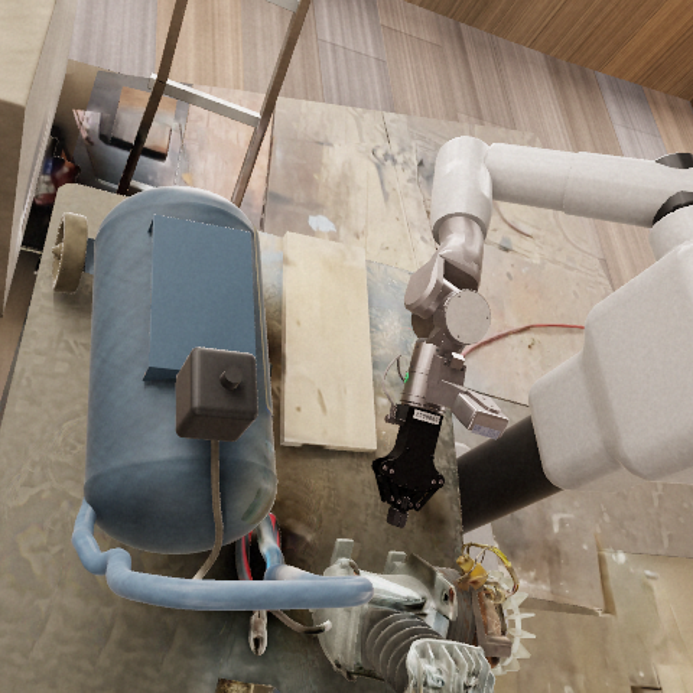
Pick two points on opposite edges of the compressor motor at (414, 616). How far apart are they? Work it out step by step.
Real span ≈ 28.4 cm
Opposite edges: (312, 614), (522, 619)
Span in pixels = √((522 − 312)² + (619 − 614)²) = 210 px
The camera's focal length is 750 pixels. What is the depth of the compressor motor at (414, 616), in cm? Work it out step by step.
Depth = focal length × real span ÷ span in pixels = 750 × 28.4 ÷ 210 = 101.4 cm
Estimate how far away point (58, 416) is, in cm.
103.1
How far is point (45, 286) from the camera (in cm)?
111.3
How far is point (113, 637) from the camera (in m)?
0.930
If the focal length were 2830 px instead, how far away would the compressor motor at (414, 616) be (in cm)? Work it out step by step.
Depth = focal length × real span ÷ span in pixels = 2830 × 28.4 ÷ 210 = 382.7 cm
